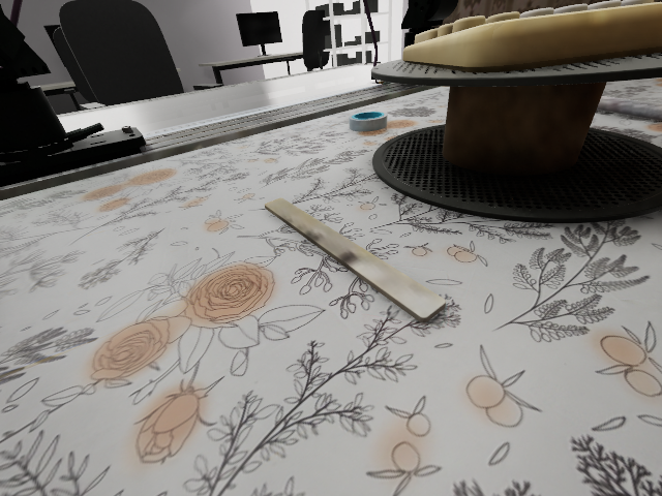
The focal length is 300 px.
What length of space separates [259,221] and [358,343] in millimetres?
109

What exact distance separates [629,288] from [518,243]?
42mm

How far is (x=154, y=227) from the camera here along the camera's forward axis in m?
0.19

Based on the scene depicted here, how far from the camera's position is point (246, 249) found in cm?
16.1

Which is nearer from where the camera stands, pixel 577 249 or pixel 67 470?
pixel 67 470

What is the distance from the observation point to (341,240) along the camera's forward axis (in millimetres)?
153

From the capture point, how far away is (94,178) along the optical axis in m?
0.29

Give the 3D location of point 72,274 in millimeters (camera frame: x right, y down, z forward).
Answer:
(-135, 14, 158)

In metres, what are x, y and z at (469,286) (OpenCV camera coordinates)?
(0.056, 0.016, 0.123)

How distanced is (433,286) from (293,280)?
61 millimetres

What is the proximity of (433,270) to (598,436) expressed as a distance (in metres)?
0.07

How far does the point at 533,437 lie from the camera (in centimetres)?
7.7

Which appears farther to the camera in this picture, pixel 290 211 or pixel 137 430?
pixel 290 211

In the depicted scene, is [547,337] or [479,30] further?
[479,30]

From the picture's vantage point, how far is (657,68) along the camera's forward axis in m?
0.11

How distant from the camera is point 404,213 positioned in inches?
6.95

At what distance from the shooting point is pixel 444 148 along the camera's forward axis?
232mm
